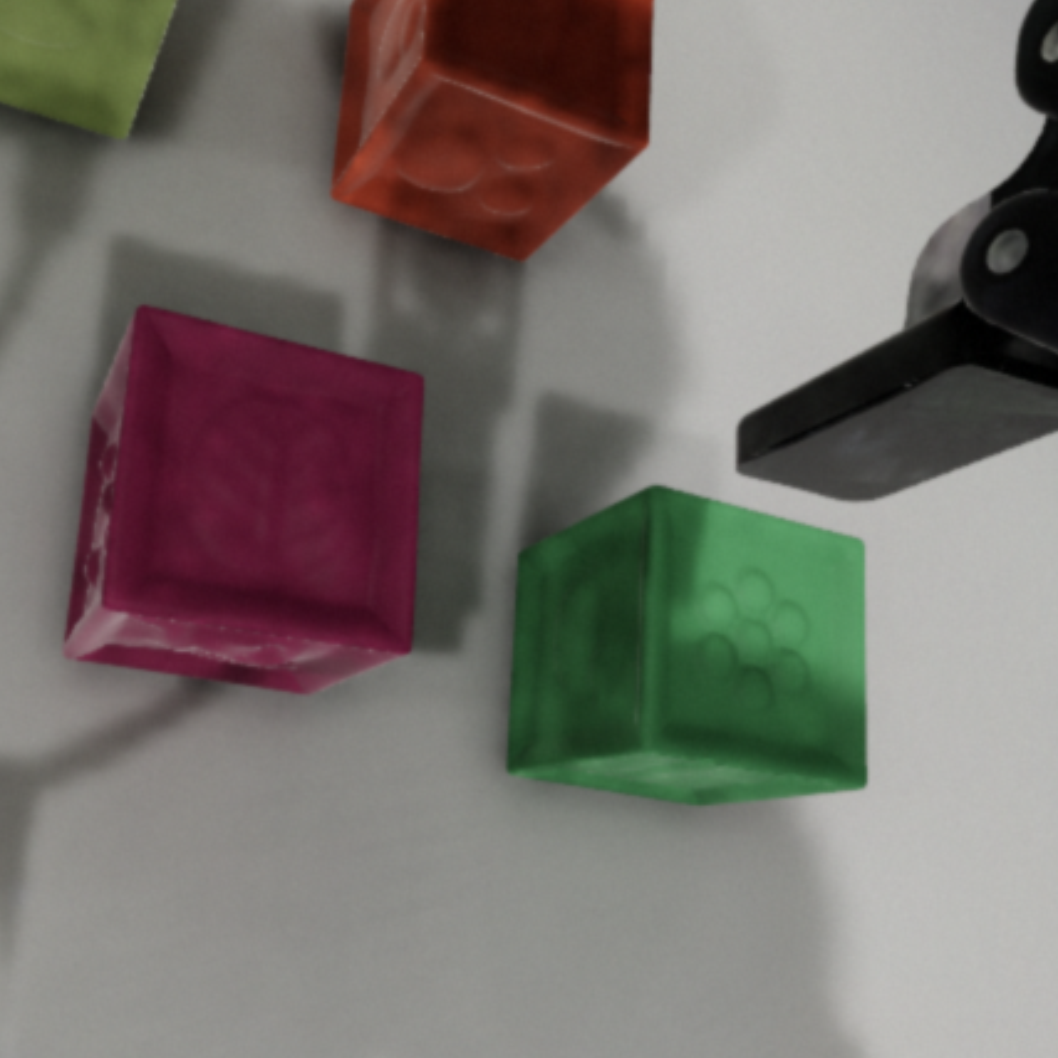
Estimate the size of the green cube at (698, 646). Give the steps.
Physical size ≈ 7.4 cm
Opposite edges: (513, 636), (864, 655)
Size in the image = √((864 − 513)² + (655 − 636)²) = 352 px
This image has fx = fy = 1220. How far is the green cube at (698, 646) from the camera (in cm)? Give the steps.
Distance = focal length × physical size / size in the image = 1220 × 7.4 / 352 = 25.6 cm
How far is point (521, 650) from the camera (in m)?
0.278
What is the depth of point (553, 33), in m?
0.250
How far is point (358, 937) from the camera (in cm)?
25.5
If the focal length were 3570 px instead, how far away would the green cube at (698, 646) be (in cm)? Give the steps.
Distance = focal length × physical size / size in the image = 3570 × 7.4 / 352 = 75.1 cm
